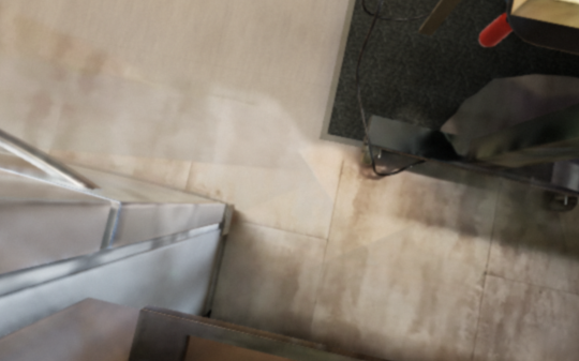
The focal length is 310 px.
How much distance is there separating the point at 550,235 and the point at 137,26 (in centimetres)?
140.9

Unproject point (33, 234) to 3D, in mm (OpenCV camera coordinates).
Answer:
(-187, 39, 223)

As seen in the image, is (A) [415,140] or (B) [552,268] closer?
(A) [415,140]

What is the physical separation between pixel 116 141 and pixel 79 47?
0.34 meters

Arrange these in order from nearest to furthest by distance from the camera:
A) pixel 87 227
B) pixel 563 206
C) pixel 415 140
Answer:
pixel 87 227 → pixel 415 140 → pixel 563 206

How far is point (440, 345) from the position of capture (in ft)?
2.99

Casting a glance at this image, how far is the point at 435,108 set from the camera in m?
0.96

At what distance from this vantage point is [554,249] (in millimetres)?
921

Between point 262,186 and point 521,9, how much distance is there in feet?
2.53

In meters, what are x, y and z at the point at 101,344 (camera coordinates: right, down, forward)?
(-0.130, 0.112, 0.213)

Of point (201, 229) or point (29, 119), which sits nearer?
point (201, 229)

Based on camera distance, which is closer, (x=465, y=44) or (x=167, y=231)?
(x=167, y=231)

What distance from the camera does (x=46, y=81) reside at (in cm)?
99.0

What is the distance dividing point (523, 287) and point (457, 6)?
2.826 ft

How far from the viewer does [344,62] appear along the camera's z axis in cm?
97.8

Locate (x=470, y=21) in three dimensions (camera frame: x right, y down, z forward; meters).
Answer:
(0.557, -0.494, 0.983)

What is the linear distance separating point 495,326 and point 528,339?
0.09 meters

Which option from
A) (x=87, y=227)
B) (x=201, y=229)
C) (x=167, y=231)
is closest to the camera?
(x=87, y=227)

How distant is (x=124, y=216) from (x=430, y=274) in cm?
86.2

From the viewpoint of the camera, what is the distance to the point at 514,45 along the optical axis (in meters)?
0.98

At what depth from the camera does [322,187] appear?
95.7 cm

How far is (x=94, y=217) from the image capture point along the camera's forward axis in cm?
29.0

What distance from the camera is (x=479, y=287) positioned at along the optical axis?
0.92 meters
